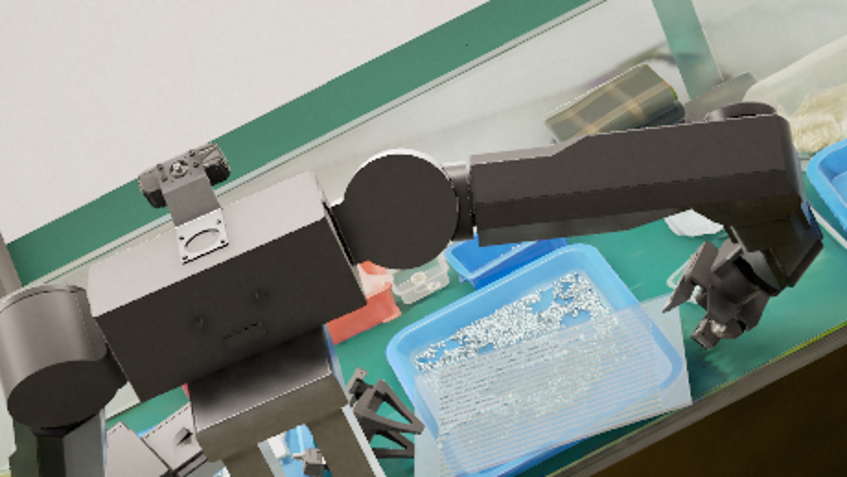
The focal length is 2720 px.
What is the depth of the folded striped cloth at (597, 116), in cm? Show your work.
Actual size ≈ 16.2 cm
Endpoints: (554, 138), (666, 82)
Size in pixels = sqrt((666 - 554)^2 + (138 - 82)^2) = 125 px
Distance from the camera = focal length * actual size / size in pixels = 2720 * 16.2 / 125 = 352.5 cm
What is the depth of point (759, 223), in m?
2.861
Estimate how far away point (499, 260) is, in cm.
349.4
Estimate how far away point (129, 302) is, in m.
2.773
